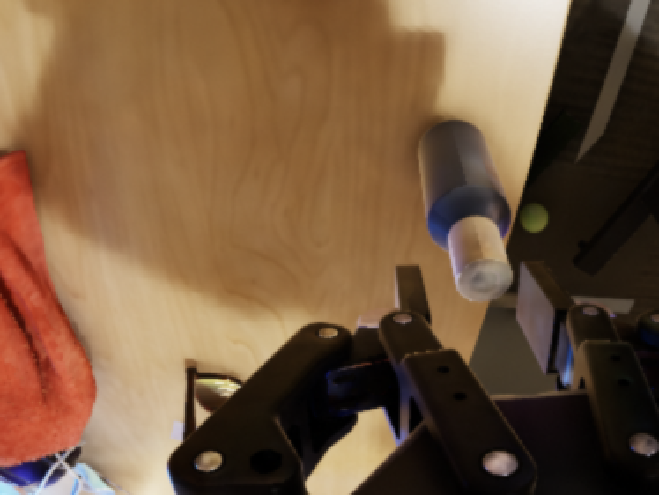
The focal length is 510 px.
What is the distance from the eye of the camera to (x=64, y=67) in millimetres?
241

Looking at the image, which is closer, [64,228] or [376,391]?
[376,391]

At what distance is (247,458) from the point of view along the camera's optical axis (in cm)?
8.1

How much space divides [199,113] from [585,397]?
8.90 inches

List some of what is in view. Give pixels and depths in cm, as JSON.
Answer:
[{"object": "blue bottle", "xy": [457, 192], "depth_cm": 19.6}]

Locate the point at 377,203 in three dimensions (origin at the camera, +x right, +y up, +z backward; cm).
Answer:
(2.7, 2.4, -28.3)

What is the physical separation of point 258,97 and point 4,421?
291 millimetres

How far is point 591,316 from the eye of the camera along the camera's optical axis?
11.7cm

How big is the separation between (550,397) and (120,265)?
0.967 feet

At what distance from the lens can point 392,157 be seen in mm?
265

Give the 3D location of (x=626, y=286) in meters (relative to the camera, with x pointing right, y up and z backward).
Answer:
(0.819, -0.101, -1.254)

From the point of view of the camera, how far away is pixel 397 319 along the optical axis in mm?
122

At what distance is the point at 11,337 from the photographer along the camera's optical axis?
28.6cm

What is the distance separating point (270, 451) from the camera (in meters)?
0.08

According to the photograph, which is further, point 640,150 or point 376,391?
point 640,150

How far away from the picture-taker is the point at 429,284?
0.32m

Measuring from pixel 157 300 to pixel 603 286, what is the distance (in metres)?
1.26

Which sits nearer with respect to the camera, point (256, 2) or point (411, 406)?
point (411, 406)
